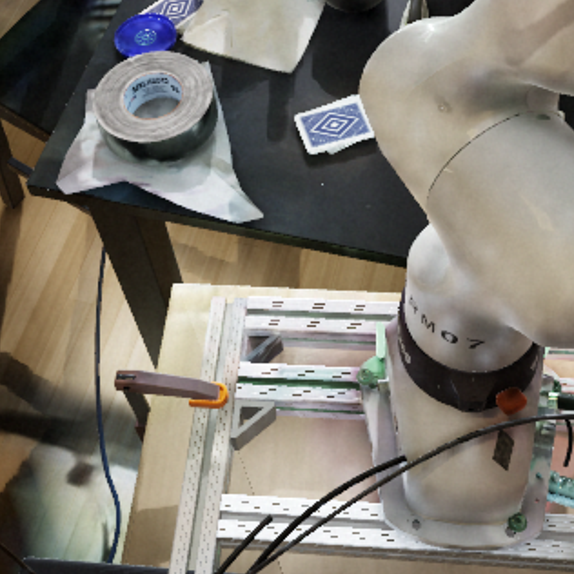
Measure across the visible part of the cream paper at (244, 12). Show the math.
True size ≈ 16.4 cm
Edges: (203, 1), (312, 30)
Size in pixels = √((312 - 203)² + (30 - 1)²) = 113 px
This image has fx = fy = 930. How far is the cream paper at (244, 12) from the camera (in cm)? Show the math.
Depth = focal length × true size / size in pixels = 930 × 16.4 / 113 = 135.0 cm
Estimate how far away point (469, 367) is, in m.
0.73
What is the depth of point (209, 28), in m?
1.30
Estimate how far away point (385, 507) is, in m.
0.81
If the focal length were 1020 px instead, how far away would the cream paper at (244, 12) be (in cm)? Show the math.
Depth = focal length × true size / size in pixels = 1020 × 16.4 / 113 = 148.0 cm
